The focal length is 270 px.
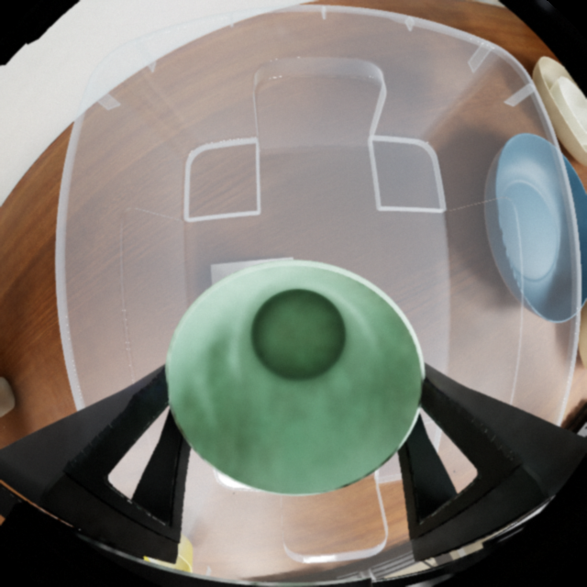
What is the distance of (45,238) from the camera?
0.23 m

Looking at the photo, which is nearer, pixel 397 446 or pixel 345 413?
pixel 397 446

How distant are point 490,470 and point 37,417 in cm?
50.4

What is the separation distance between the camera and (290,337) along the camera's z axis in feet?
0.50

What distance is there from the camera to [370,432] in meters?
0.09

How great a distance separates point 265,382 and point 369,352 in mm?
59

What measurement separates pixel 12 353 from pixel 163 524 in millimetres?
433

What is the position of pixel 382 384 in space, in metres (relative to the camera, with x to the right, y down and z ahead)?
(0.034, 0.035, 0.093)

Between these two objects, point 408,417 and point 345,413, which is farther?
point 345,413

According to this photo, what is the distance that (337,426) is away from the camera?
0.332 ft

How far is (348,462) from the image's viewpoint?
79 mm

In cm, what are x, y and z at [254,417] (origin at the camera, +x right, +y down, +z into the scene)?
(-1.7, 5.4, 10.7)

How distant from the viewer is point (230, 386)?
0.11 metres

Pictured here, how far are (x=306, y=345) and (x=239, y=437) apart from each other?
71 mm

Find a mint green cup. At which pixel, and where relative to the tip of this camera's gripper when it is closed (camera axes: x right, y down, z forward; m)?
[245, 385], offset (-0.023, 0.017, 0.023)

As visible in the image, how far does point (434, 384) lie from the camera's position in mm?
63

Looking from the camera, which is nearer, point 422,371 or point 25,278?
point 422,371

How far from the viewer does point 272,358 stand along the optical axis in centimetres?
15.2
